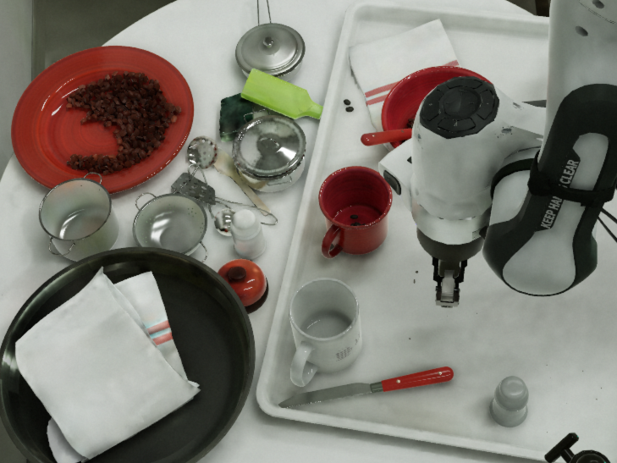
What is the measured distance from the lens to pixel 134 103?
5.064ft

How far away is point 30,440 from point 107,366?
0.423 feet

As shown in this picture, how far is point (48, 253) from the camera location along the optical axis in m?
1.438

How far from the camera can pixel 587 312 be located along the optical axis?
4.355 feet

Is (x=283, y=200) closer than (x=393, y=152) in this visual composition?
No

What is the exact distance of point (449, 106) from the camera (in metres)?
0.978

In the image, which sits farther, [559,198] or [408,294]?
[408,294]

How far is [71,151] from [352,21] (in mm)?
441

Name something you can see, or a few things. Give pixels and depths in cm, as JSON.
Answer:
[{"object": "white cloth", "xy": [108, 385], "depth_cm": 126.2}, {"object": "small white container", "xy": [253, 238], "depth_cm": 136.9}, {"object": "red handled knife", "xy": [292, 402], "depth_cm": 129.4}, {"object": "red plate", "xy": [34, 118], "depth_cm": 153.4}, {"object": "grey shaker", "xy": [503, 409], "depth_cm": 123.2}, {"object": "red mug", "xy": [353, 189], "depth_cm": 140.1}]

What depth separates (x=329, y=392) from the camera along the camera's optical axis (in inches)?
51.06

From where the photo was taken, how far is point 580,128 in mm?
825

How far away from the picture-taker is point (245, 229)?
135.5cm

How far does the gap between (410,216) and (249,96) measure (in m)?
0.287

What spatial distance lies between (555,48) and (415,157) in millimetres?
223

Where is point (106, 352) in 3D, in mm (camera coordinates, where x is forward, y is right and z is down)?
(1262, -236, 141)

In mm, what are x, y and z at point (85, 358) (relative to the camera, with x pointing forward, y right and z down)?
(1258, -260, 148)

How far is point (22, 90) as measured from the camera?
231.3 centimetres

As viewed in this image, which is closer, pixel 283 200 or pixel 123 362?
pixel 123 362
